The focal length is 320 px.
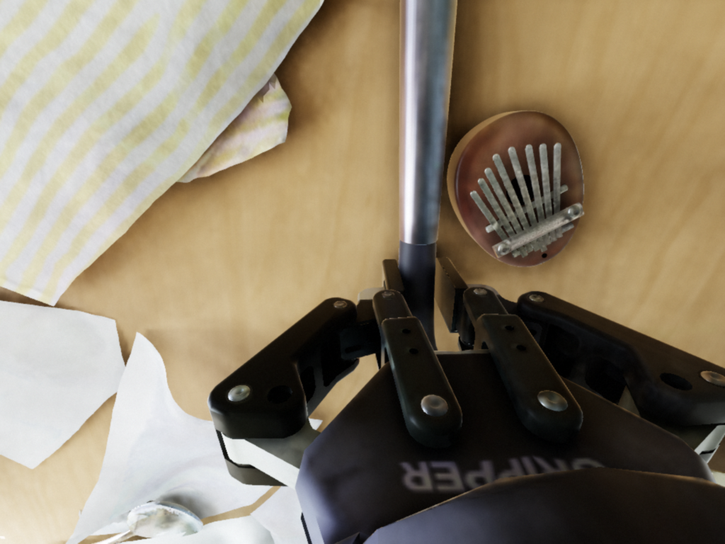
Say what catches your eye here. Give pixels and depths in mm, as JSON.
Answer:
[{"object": "spatula", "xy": [430, 64], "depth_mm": 114}, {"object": "silver spoon", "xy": [142, 523], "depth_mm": 249}]

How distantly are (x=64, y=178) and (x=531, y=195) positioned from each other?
180 mm

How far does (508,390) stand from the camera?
0.08 metres

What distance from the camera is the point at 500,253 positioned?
144 millimetres

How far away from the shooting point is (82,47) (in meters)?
0.10

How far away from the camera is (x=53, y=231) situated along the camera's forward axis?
5.13 inches

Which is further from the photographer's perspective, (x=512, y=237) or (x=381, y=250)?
(x=381, y=250)

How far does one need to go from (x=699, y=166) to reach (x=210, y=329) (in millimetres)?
263

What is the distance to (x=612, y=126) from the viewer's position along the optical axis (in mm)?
145

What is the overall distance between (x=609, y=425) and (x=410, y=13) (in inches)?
5.27

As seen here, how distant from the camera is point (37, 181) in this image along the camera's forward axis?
0.12m

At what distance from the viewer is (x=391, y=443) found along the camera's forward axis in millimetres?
68

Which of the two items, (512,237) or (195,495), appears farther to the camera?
(195,495)

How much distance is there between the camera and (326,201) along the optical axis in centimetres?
15.7

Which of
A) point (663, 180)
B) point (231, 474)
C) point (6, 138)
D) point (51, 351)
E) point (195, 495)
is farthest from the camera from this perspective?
point (195, 495)

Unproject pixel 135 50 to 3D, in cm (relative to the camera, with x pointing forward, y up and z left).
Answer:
(10.3, 7.0, 7.2)

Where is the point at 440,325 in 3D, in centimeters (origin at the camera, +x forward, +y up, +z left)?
(18.8, -3.1, -4.5)

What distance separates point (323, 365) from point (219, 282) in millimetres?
87
